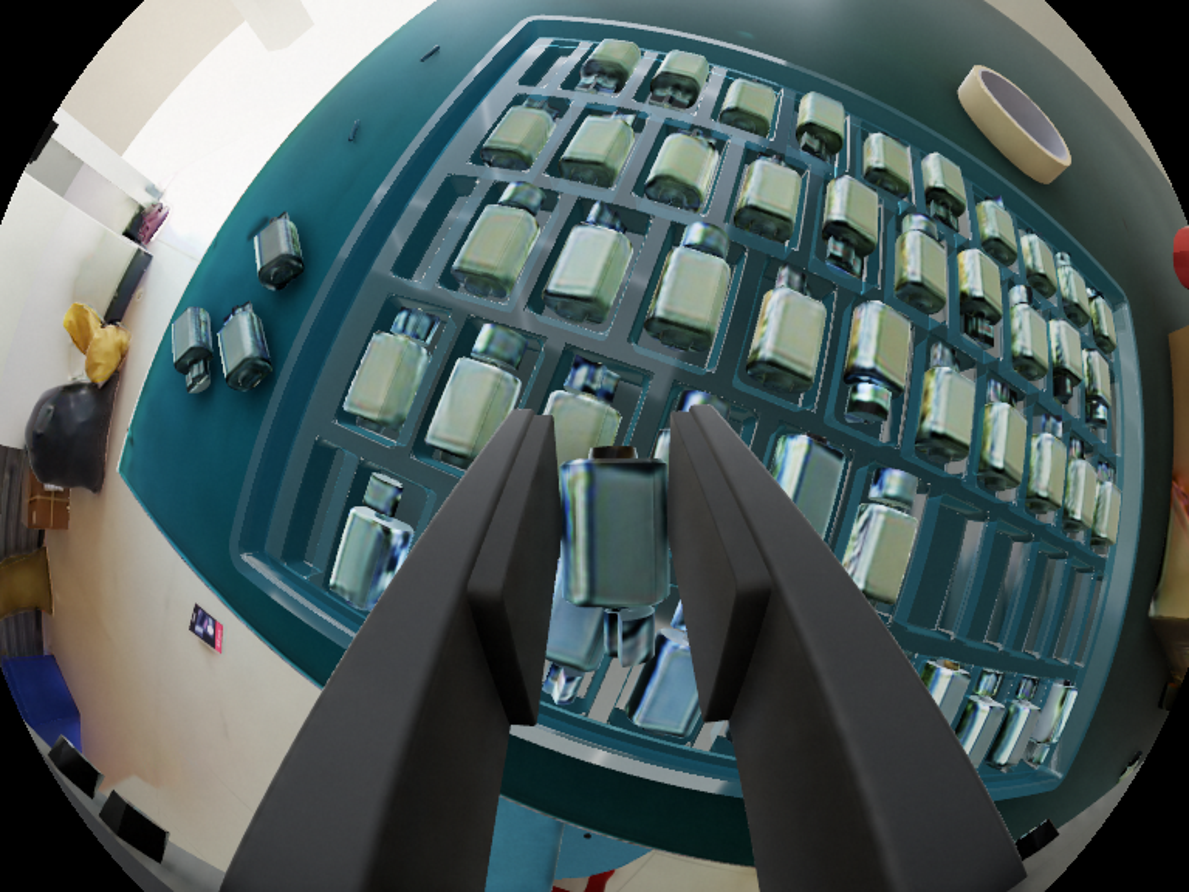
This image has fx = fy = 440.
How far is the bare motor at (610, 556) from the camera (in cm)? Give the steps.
Actual size: about 1.9 cm
Edge pixels: (560, 557), (668, 555)
Size in pixels = sqrt((668 - 560)^2 + (557 - 555)^2) = 108 px
Distance from the camera = focal length * actual size / size in pixels = 440 * 1.9 / 108 = 7.7 cm
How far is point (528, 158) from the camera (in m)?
0.13
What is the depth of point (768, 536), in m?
0.04
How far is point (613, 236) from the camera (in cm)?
11.5
